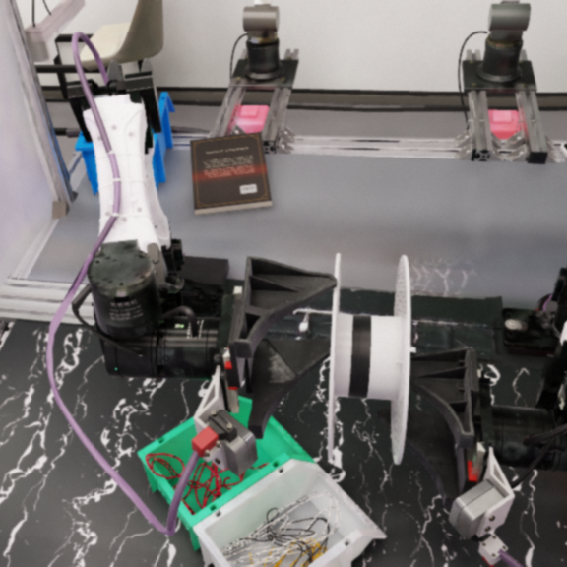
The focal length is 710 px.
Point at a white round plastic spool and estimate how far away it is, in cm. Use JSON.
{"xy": [362, 364], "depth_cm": 65.7}
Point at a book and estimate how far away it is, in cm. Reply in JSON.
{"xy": [230, 177], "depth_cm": 134.9}
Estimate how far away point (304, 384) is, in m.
1.011
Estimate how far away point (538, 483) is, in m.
0.869
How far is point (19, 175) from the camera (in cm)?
123.6
